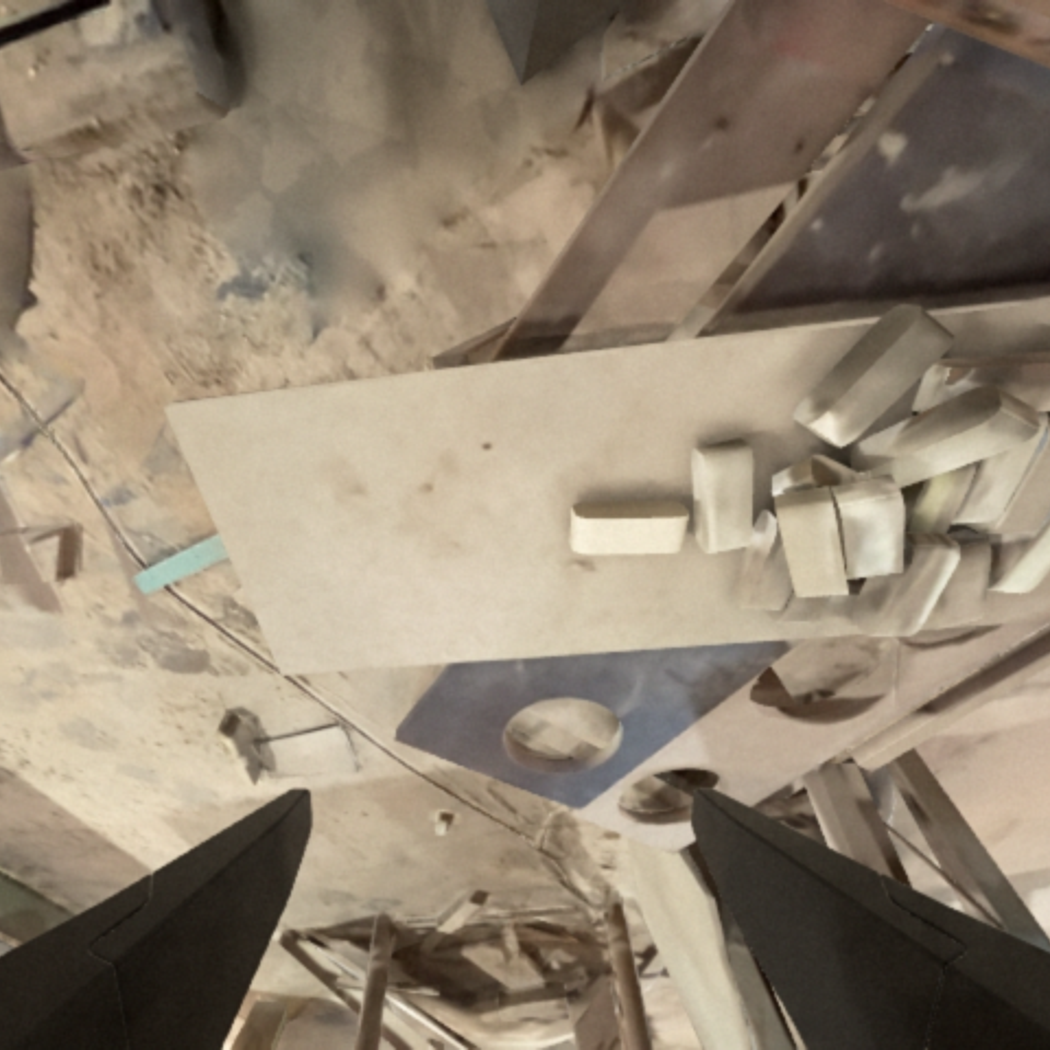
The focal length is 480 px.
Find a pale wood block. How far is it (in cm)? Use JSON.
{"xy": [591, 526], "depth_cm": 26.5}
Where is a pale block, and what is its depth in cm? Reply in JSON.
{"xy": [792, 475], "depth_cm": 25.2}
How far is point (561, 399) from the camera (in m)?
0.251
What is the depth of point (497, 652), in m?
0.342
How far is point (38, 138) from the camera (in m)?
0.547
